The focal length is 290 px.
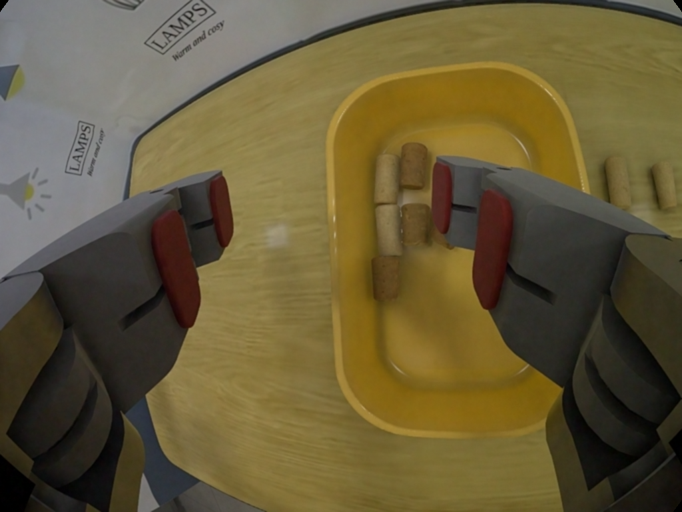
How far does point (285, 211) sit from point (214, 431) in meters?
0.310

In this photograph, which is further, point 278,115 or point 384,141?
point 278,115

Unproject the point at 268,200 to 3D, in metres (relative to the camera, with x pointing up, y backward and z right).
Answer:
(0.057, -0.285, -0.074)

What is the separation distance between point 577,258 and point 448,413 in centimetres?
17.4

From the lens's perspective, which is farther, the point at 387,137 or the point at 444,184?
the point at 387,137

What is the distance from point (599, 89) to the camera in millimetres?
158

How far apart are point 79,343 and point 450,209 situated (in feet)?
0.413

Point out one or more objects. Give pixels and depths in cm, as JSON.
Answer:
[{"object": "light beige cork", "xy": [392, 231], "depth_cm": 21.4}, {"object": "brown cork", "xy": [408, 174], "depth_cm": 20.7}]

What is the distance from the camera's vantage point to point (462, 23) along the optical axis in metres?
0.207

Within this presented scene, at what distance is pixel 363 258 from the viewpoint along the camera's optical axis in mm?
217

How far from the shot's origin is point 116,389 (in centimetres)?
4.4

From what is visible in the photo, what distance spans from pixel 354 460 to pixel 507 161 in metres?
0.309

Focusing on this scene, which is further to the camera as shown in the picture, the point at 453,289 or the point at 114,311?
the point at 453,289

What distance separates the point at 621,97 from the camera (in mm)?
148

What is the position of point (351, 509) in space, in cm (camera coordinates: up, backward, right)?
(-28.8, -24.0, 1.2)

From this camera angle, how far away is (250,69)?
30.7 centimetres

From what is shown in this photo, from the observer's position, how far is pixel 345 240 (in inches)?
7.63

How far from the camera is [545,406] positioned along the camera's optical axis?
0.444ft
